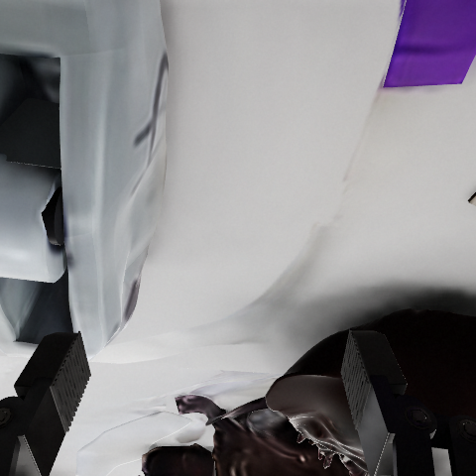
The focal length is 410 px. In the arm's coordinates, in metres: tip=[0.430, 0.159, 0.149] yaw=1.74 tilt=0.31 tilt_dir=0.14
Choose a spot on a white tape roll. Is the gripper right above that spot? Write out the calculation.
White tape roll: pixel (21, 202)
Where the gripper would land: (229, 107)
Error right in the picture ~ -0.067 m
Error up in the picture ~ 0.009 m, ignoring height (the point only appears below the landing spot because of the viewpoint)
Picture right, in the arm's axes = (cos(yaw), sin(yaw)) = (cos(1.74), sin(1.74)) = (-0.168, 0.986)
Picture up, in the arm's axes = (-sin(yaw), cos(yaw)) = (-0.986, -0.168)
Move = error right * picture right + error up * picture up = -0.067 * (-0.168, 0.986) + 0.009 * (-0.986, -0.168) = (0.002, -0.068) m
Target = tip + move = (0.430, 0.159) + (0.002, -0.068) = (0.432, 0.091) m
Length of the move = sqrt(0.002**2 + (-0.068)**2) = 0.068 m
Lined up (within 0.02 m)? 0.068 >= 0.02, so no
